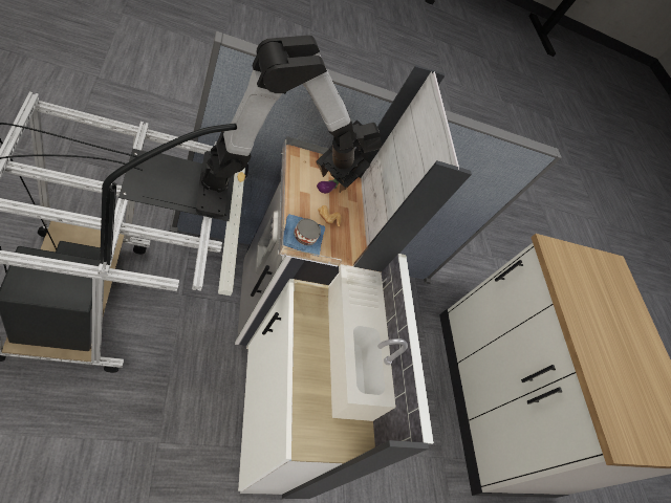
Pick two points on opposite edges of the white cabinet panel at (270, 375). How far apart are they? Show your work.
Real size ≈ 46.1 cm
Edges: (264, 476), (276, 302)
Apparent size = √((276 - 264)² + (476 - 302)²) = 174 px
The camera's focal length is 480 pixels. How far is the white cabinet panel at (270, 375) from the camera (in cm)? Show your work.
Distance = focal length × real size / apparent size = 480 × 46.1 / 174 = 127.2 cm
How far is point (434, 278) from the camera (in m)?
2.240
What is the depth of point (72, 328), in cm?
126.5
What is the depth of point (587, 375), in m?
1.378
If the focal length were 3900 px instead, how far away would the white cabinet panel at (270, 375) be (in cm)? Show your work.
Distance = focal length × real size / apparent size = 3900 × 46.1 / 174 = 1033.3 cm
